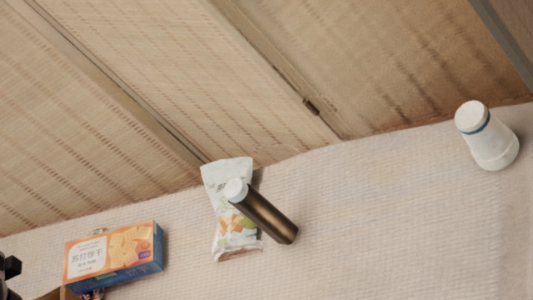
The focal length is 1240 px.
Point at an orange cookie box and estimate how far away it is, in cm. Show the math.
Position in the image: (136, 242)
Edge pixels: (63, 270), (164, 243)
Size in the image = √((164 - 63)² + (270 - 243)²) = 105 px
Actual size ≈ 20.5 cm
Depth = focal length · actual size / size in the image = 1240 · 20.5 / 105 = 242.1 cm
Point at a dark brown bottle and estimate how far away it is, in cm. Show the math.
Position in the image: (257, 212)
Edge pixels: (256, 225), (274, 205)
Size in the image = √((274 - 256)² + (225 - 205)²) = 27 px
Actual size ≈ 4.7 cm
Depth = focal length · actual size / size in the image = 1240 · 4.7 / 27 = 215.9 cm
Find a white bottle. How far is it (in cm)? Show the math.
Position in the image: (483, 144)
Edge pixels: (471, 154), (510, 128)
Size in the image = √((510 - 471)² + (154 - 128)²) = 47 px
Actual size ≈ 7.5 cm
Depth = focal length · actual size / size in the image = 1240 · 7.5 / 47 = 197.9 cm
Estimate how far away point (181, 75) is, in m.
2.326
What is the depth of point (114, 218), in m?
2.468
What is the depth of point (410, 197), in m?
2.069
